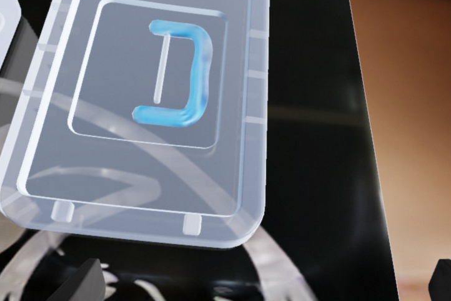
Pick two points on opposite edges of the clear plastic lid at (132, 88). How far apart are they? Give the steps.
Real size ≈ 18.8 cm
Edge pixels: (26, 77), (267, 102)
Size in pixels = √((267 - 26)² + (102 - 77)²) = 242 px
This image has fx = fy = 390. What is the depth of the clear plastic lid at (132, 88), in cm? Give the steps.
Depth = focal length · real size / size in pixels = 390 · 18.8 / 242 = 30.3 cm
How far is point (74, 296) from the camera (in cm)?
9.6
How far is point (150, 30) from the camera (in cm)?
34.8
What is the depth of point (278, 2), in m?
0.399
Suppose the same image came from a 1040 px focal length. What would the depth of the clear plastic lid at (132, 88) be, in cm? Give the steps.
Depth = focal length · real size / size in pixels = 1040 · 18.8 / 242 = 80.8 cm
